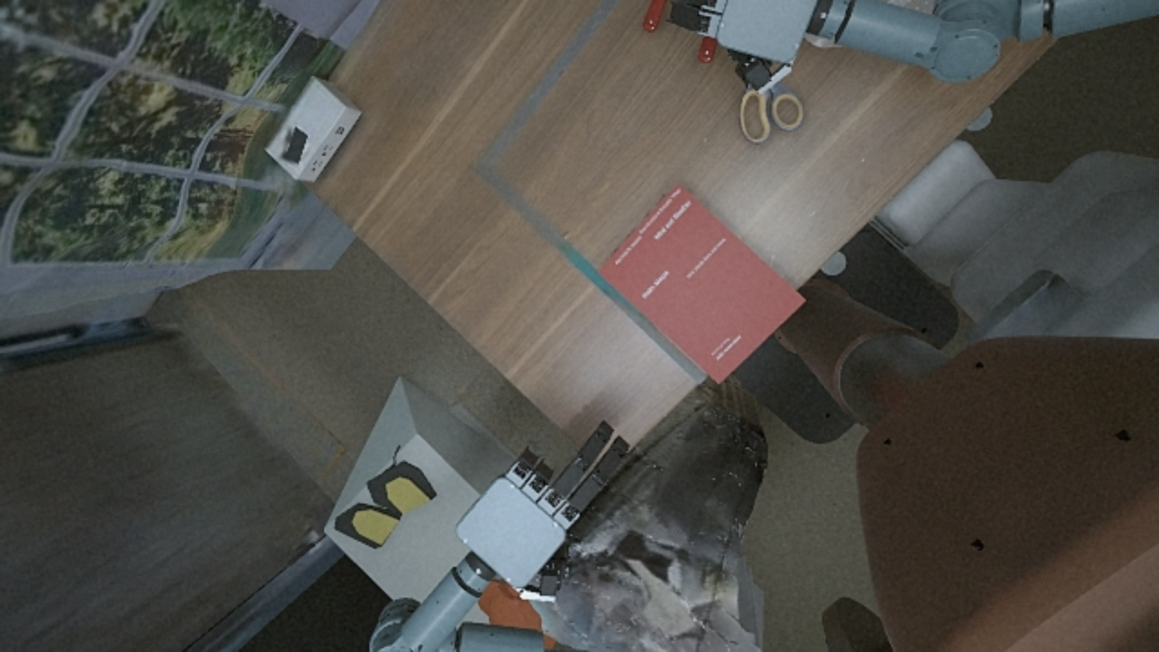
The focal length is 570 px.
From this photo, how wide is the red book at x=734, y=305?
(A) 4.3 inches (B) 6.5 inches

B

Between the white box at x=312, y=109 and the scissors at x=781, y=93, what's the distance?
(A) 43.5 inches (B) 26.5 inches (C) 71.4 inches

B

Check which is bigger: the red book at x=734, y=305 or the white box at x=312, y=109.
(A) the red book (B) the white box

A

